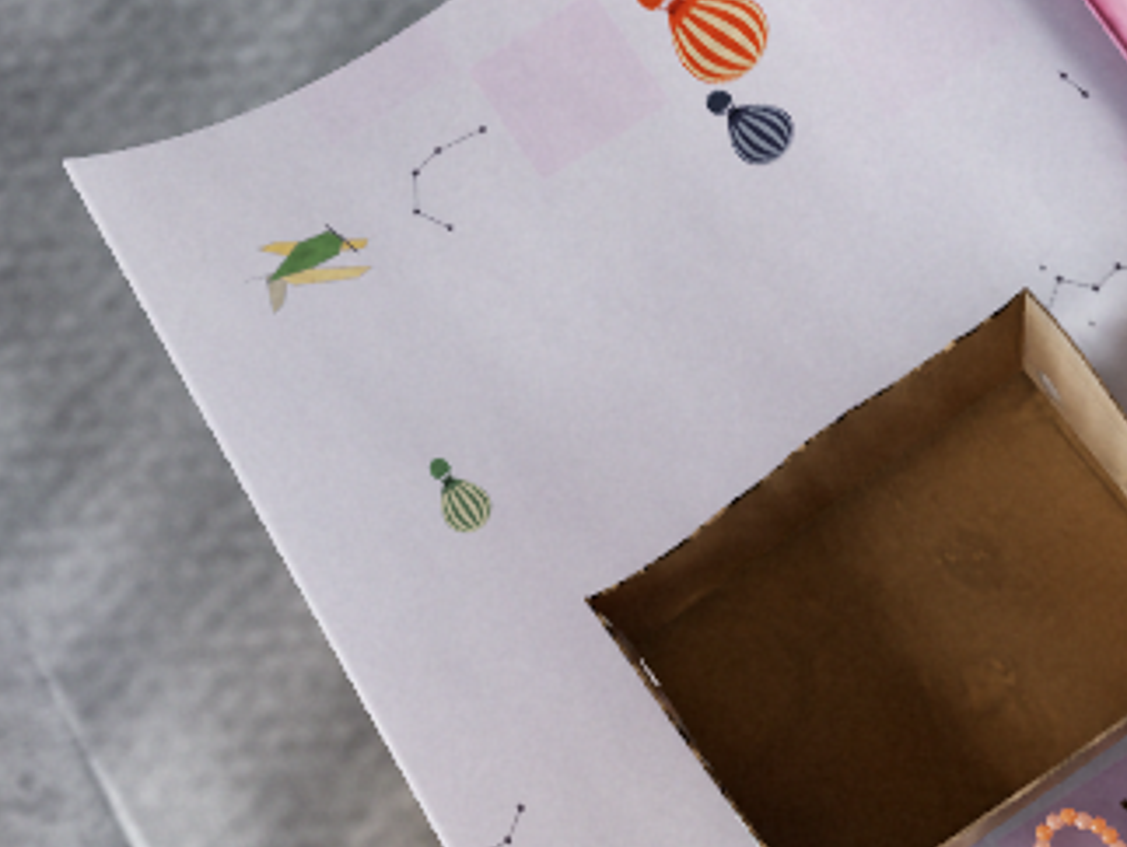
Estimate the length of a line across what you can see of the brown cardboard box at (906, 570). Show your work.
Real span: about 23.6 cm
Edge pixels: (812, 437), (1057, 783)
Apparent span = sqrt((1057 - 812)^2 + (783 - 437)^2) = 424 px
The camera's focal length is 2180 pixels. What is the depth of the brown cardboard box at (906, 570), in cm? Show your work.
Depth = focal length * real span / apparent span = 2180 * 23.6 / 424 = 121.3 cm
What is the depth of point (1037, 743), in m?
1.262
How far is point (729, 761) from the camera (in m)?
1.277
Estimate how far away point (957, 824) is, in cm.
125.6
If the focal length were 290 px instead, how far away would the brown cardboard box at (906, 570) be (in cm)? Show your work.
Depth = focal length * real span / apparent span = 290 * 23.6 / 424 = 16.1 cm
